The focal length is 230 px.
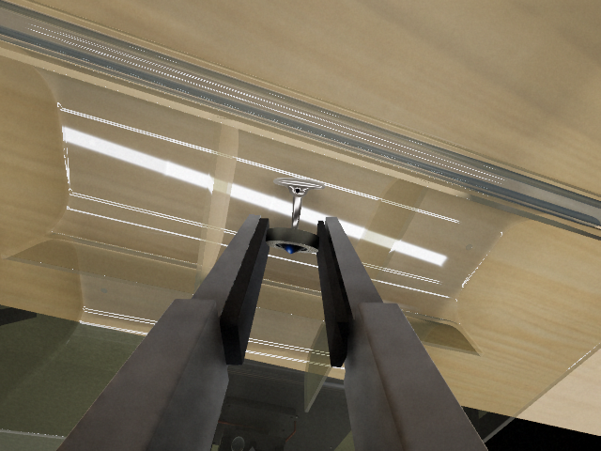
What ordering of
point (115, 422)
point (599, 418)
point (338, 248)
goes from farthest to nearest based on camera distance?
point (599, 418) → point (338, 248) → point (115, 422)

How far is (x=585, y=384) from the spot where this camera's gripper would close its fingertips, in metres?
0.225

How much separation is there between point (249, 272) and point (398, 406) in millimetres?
35

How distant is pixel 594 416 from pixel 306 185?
27.8cm

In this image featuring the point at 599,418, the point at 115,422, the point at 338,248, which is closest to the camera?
the point at 115,422

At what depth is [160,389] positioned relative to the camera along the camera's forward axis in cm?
2.4

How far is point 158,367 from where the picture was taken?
0.026m

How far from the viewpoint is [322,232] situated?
70mm

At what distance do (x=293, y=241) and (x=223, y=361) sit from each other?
0.110 ft

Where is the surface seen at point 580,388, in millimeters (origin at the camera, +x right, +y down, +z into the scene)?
(186, 108, 150)

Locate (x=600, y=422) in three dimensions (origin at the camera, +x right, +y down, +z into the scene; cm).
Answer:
(22.3, 14.6, 16.8)

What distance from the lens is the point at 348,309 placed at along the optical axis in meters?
0.042

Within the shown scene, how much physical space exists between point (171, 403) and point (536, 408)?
0.821ft

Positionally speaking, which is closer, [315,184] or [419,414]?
[419,414]

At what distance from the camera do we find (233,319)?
0.126 feet

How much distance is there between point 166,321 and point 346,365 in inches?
1.28

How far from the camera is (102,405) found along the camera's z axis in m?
0.022

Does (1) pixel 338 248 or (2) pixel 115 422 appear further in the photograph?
(1) pixel 338 248

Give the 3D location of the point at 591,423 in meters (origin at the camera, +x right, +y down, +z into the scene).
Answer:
(0.217, 0.147, 0.168)

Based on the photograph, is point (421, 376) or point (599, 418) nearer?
point (421, 376)

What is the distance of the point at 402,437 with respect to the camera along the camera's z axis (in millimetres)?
21

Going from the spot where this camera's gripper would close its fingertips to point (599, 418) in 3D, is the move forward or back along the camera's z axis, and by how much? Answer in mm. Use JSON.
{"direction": "forward", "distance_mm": 84}

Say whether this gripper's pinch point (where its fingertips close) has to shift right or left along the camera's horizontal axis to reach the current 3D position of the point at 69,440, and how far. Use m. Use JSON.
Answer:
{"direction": "left", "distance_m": 0.018}

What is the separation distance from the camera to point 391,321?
3.3cm

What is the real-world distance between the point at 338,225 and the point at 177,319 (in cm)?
5.3

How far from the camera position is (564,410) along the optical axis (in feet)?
0.526

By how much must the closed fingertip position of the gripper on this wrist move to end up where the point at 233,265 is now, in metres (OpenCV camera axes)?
(-0.013, 0.006, -0.030)
